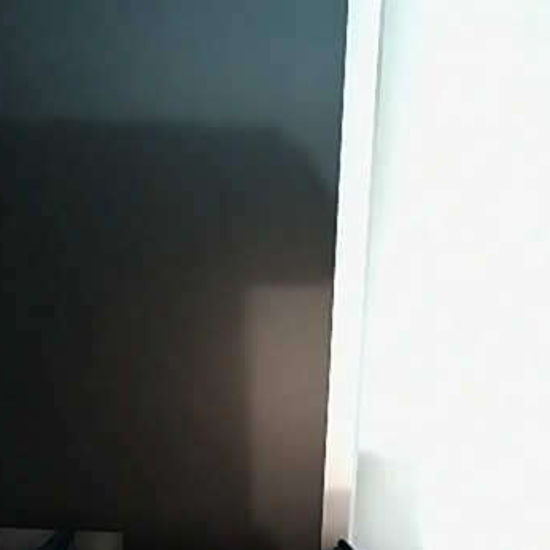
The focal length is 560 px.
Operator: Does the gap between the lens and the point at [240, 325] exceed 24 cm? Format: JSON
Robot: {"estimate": false}
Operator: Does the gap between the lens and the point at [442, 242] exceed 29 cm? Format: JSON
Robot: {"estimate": false}
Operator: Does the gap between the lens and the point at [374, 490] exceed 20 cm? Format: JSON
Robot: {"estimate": false}
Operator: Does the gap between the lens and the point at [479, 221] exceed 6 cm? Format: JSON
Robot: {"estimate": true}
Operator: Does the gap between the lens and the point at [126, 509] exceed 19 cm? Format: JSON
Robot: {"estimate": false}
